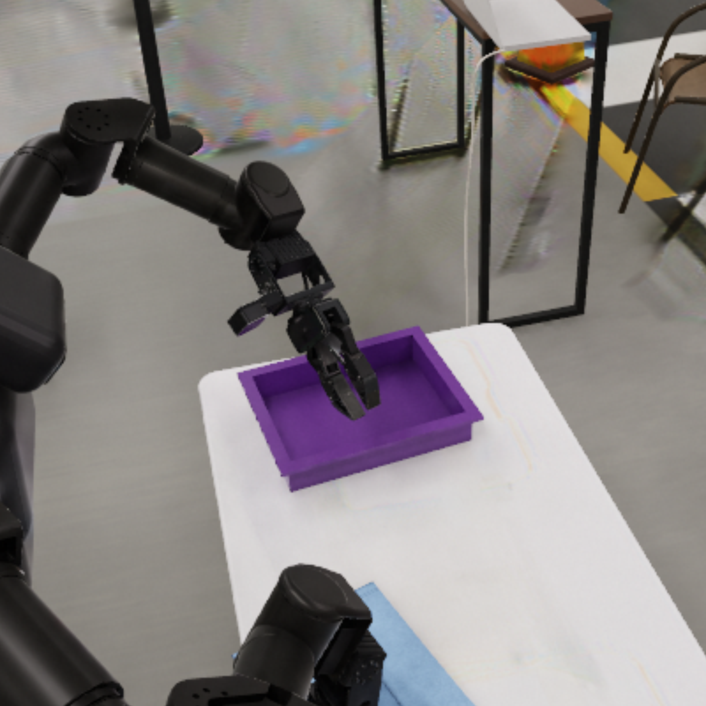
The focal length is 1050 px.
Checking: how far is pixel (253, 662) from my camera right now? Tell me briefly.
That's 0.95 m.

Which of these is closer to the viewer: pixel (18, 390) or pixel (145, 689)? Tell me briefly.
pixel (18, 390)

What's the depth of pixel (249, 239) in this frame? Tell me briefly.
Maybe 1.55 m.

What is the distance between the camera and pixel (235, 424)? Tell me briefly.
Close to 1.82 m.

